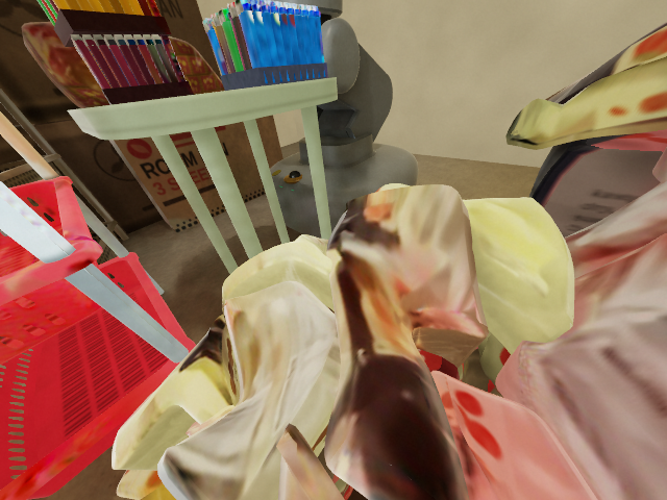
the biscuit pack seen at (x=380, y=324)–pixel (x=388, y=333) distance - 0.008 m.
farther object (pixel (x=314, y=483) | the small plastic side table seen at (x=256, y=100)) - The small plastic side table seen at (x=256, y=100).
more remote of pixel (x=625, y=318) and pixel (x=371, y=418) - Pixel (x=625, y=318).
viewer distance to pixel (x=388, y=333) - 0.118 m.
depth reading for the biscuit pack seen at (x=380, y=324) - 0.124 m.
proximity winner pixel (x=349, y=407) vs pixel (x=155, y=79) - Pixel (x=349, y=407).
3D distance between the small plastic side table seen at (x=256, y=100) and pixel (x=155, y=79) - 0.270 m.
